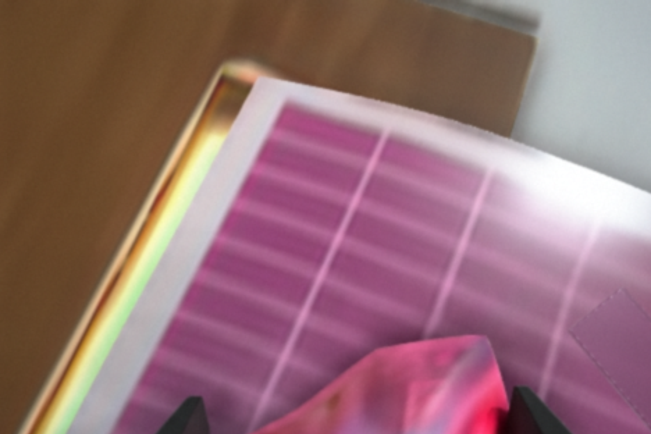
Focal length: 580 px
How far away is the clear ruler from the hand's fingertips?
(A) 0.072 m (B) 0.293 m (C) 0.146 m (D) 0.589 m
A
